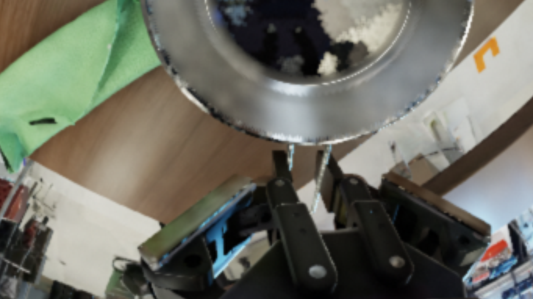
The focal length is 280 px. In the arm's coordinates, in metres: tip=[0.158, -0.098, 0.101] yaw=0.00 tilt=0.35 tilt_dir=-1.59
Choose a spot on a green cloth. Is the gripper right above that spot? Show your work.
Green cloth: pixel (85, 52)
Spot straight below the gripper: (284, 83)
Offset right in the picture ≈ -0.164 m
Offset up in the picture ≈ 0.049 m
Picture right, in the arm's axes = (cos(yaw), sin(yaw)) = (cos(0.00), sin(0.00)) = (1.000, 0.000)
Picture up, in the arm's axes = (-sin(yaw), cos(yaw)) = (0.000, 1.000)
Move = offset right × picture right + offset up × picture up = -0.164 × (1.000, 0.000) + 0.049 × (0.000, 1.000) = (-0.164, 0.049) m
New position = tip + move = (0.158, -0.098) + (-0.164, 0.049) = (-0.006, -0.049) m
Length of the move = √((-0.164)² + 0.049²) = 0.171 m
Lined up (within 0.02 m)? 0.171 ≥ 0.02, so no
